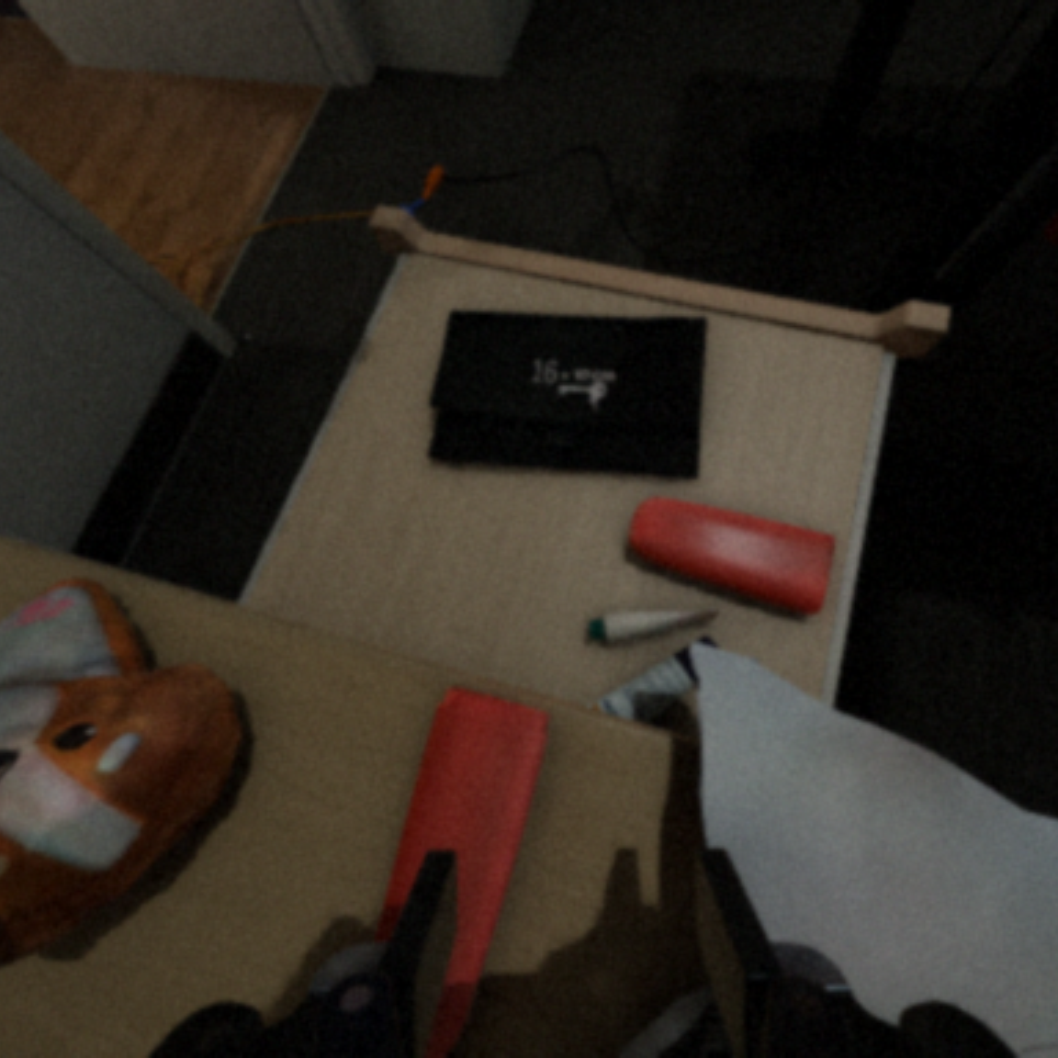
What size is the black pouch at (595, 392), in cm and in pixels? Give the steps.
Actual span: about 16.5 cm
Endpoints: (433, 383), (702, 398)
Span in the image = sqrt((702 - 433)^2 + (398 - 383)^2) = 269 px
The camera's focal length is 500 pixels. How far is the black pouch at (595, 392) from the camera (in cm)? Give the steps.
Depth = focal length * actual span / span in the image = 500 * 16.5 / 269 = 30.7 cm
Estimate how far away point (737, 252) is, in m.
1.173
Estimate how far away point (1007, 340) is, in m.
1.054
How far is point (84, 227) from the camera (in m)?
0.873
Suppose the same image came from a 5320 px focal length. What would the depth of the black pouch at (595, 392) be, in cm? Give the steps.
Depth = focal length * actual span / span in the image = 5320 * 16.5 / 269 = 326.3 cm
